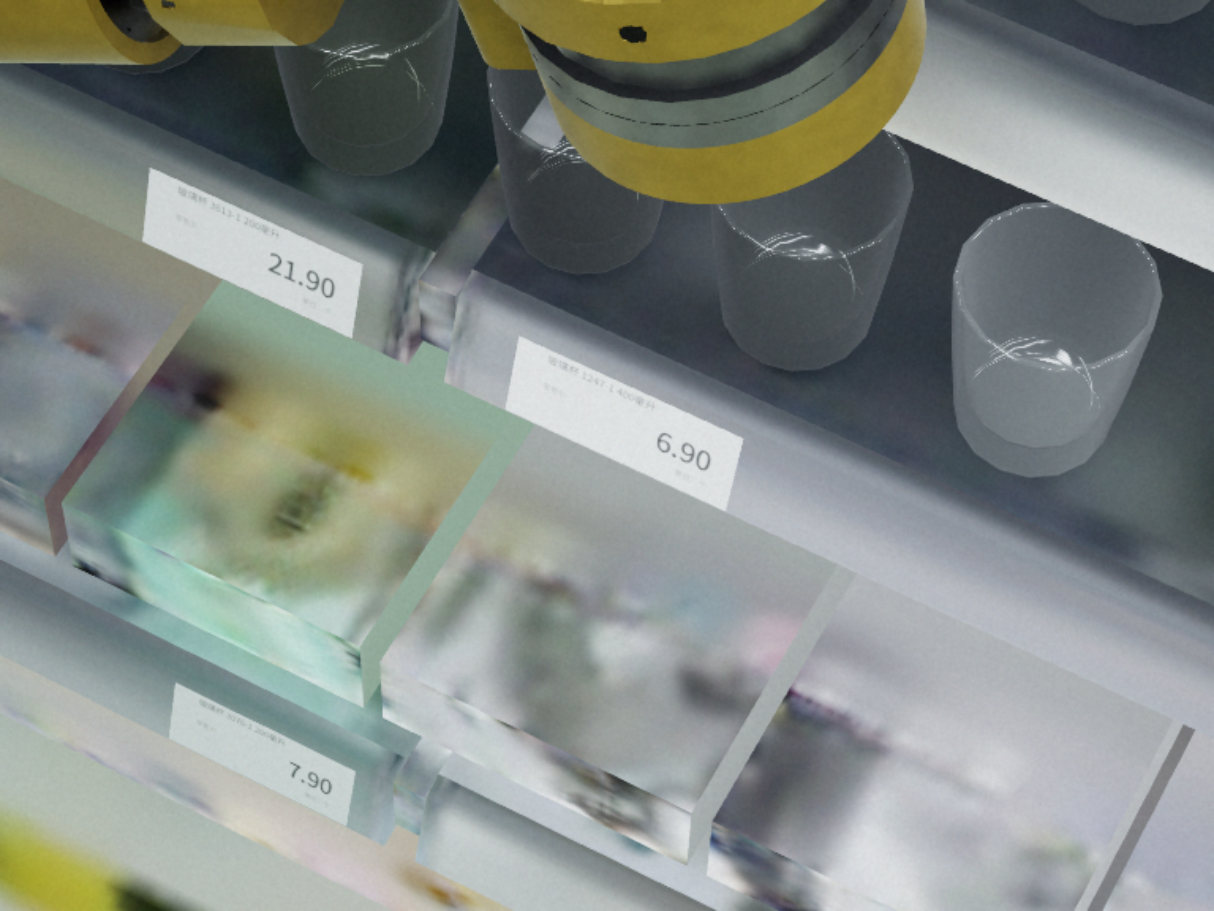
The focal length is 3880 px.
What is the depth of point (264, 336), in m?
1.80
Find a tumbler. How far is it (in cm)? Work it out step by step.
Location: (1014, 306)
Edge pixels: (951, 305), (1131, 379)
Size in the image = √((1131 − 951)² + (379 − 305)²) = 195 px
Physical size ≈ 7.0 cm
Distance = focal length × physical size / size in the image = 3880 × 7.0 / 195 = 139.3 cm
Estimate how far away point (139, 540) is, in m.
1.74
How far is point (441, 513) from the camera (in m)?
1.75
